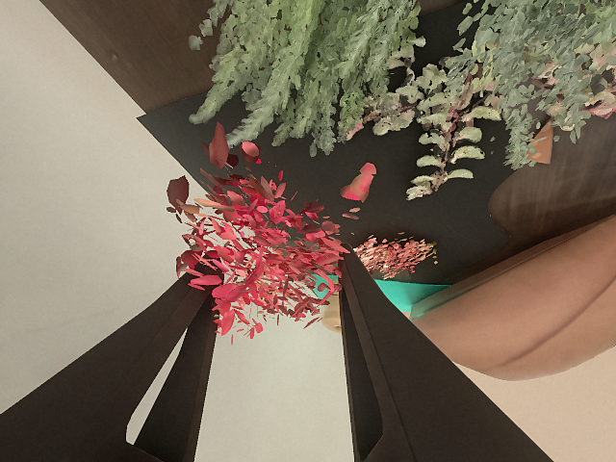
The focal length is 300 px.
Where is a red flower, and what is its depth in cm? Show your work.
Pixel: (326, 259)
Endpoints: (176, 258), (338, 229)
Span in the image = sqrt((338 - 176)**2 + (258 - 229)**2) = 165 px
Physical span ~ 5.1 cm
Depth = focal length * physical span / span in the image = 300 * 5.1 / 165 = 9.3 cm
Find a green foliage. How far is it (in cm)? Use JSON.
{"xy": [560, 25], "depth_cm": 8.8}
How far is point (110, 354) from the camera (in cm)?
6.1
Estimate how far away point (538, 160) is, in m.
0.254
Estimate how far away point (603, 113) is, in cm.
19.1
